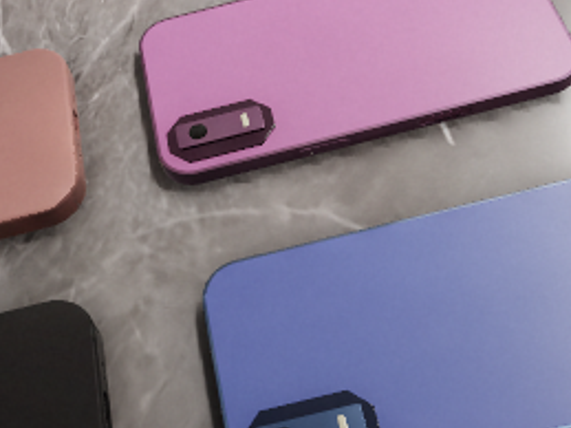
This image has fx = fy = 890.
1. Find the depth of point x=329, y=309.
Relative to the camera, point x=329, y=309 sits at a depth of 26.8 centimeters.
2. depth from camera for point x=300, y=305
Measured from the camera, point x=300, y=305 is 27.0 centimeters away.
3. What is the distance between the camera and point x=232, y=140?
The distance between the lens and point x=232, y=140 is 30.0 centimeters.
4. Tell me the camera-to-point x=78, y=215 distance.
The depth of point x=78, y=215 is 30.3 centimeters.
